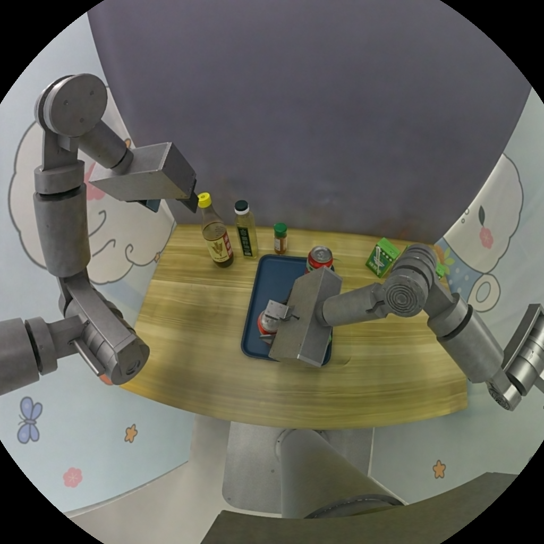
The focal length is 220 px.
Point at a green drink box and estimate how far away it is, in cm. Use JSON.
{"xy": [381, 255], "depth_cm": 54.2}
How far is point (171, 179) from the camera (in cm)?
24.0
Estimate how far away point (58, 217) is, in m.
0.13
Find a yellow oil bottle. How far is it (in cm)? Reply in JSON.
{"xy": [245, 217], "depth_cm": 50.9}
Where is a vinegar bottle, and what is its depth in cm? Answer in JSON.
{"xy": [218, 237], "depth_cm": 51.9}
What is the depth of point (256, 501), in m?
0.49
